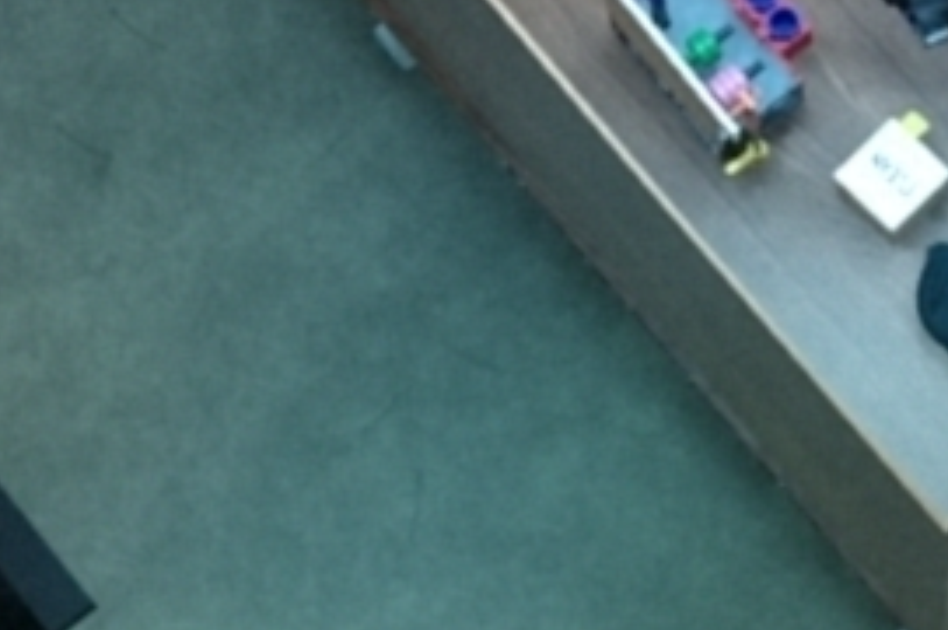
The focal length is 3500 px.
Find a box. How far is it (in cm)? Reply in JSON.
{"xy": [869, 183], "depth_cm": 446.3}
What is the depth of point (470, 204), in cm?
536.8
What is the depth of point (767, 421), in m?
4.260
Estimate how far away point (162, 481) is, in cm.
534.2
